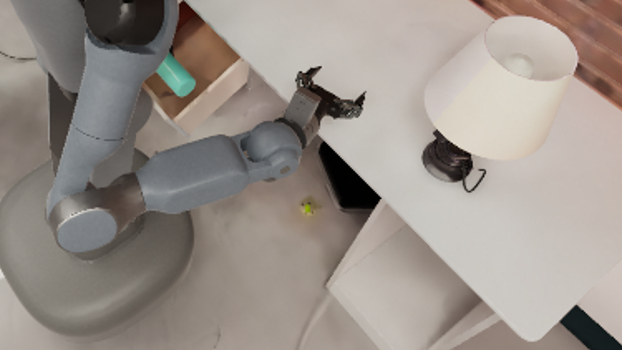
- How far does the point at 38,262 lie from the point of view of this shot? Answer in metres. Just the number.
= 1.49
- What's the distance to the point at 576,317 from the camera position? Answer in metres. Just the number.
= 2.02
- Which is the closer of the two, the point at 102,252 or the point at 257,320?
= point at 102,252
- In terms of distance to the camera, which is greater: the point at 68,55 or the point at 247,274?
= point at 247,274
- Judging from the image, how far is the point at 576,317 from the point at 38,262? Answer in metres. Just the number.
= 1.64
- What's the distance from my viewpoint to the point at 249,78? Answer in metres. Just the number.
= 1.58
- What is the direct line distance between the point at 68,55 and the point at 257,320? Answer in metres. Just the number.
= 1.16
